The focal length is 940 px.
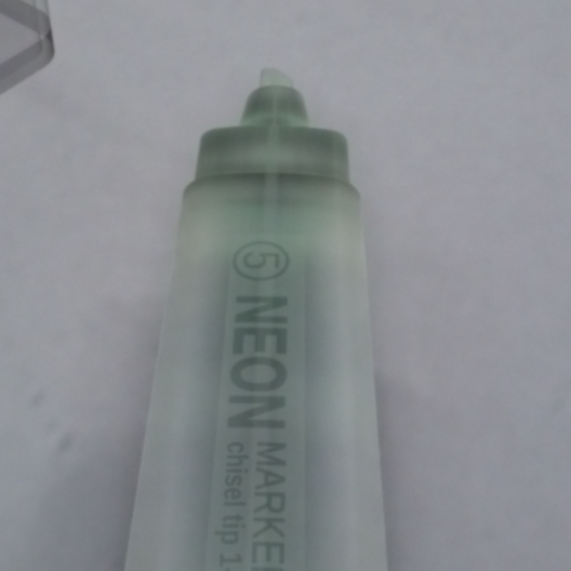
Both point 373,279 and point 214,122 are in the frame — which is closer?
point 373,279

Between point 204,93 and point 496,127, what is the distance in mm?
55

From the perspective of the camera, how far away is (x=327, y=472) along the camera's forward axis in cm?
9.1

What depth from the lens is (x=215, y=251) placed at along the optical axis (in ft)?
0.372

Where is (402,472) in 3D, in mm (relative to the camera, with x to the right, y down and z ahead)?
(16, 26, 132)

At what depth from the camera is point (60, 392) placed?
0.139 meters

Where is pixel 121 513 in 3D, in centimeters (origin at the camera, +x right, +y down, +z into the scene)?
(-2.2, 3.1, 12.7)

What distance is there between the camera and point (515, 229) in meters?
0.160

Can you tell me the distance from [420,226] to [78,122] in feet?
0.217

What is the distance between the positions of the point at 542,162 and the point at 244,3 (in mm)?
71

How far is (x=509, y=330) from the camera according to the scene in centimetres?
14.7

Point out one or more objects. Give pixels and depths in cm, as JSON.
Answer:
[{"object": "green highlighter pen", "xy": [289, 456], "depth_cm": 9.2}]

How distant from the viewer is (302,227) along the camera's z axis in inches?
4.57

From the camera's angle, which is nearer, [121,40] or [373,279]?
[373,279]

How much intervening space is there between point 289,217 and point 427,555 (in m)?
0.048

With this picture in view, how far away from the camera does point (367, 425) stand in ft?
0.319

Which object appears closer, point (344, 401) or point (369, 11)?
point (344, 401)

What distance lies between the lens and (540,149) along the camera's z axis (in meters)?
0.172
